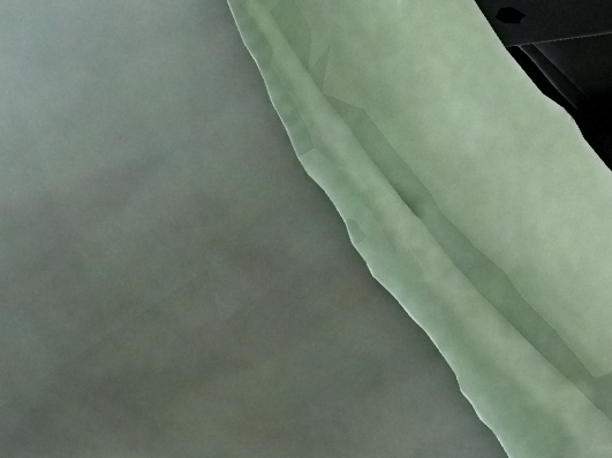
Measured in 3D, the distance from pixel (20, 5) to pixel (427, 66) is 7.1 cm.
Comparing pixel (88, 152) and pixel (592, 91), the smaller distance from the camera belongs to pixel (88, 152).
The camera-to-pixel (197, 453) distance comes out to 49.8 cm.
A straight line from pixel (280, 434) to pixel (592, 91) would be 11.7 cm long.
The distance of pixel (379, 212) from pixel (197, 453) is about 6.4 cm.
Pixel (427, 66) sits 44.1 cm from the camera.
